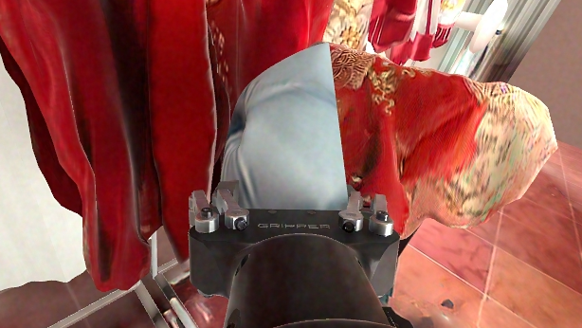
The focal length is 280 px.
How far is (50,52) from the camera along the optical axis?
19.3cm

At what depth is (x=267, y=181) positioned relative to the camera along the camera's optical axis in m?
0.187

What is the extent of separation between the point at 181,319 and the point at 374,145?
2.599 feet

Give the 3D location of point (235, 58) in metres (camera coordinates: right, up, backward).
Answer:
(-0.092, 0.174, -0.445)

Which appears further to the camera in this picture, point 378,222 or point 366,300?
point 378,222

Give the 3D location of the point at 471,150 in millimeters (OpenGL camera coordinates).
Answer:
(298, 24, -470)

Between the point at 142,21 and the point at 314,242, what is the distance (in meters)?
0.326

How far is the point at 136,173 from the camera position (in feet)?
1.209

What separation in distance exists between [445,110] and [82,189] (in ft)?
1.628

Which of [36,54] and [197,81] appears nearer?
[36,54]

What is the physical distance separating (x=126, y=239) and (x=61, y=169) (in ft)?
0.618

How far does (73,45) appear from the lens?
0.745 ft

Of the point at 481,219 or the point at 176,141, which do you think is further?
the point at 481,219

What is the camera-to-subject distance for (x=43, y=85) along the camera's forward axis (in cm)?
19.1

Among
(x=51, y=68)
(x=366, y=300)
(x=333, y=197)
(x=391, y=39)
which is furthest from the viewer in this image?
(x=391, y=39)

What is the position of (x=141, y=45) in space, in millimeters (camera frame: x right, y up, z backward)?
(-173, 137, -307)

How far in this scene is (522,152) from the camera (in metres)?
0.428

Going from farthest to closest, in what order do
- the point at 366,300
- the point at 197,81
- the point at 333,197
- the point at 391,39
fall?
the point at 391,39 → the point at 197,81 → the point at 333,197 → the point at 366,300

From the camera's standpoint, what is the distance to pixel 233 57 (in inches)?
17.30

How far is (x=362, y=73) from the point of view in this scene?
17.51 inches

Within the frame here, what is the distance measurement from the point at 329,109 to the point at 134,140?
274 millimetres

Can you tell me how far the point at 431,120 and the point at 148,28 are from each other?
17.03 inches

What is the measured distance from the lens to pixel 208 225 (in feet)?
0.376
